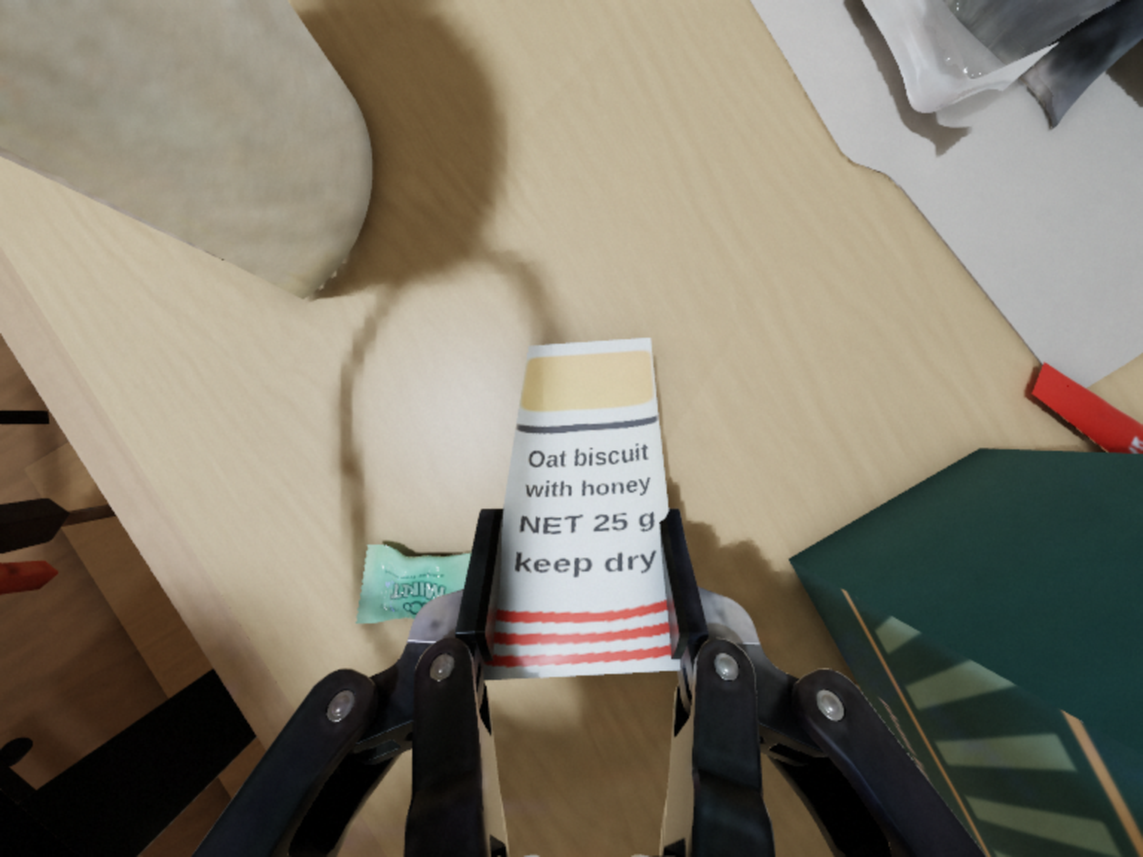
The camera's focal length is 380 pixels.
**Please work out how wide the white packet seen at (603, 461) is.**
1.9 inches

**How long is the white packet seen at (603, 461) at its longest point?**
4.2 inches

**If I'm looking through this camera, how far away is the white packet seen at (603, 461)?**
4.6 inches

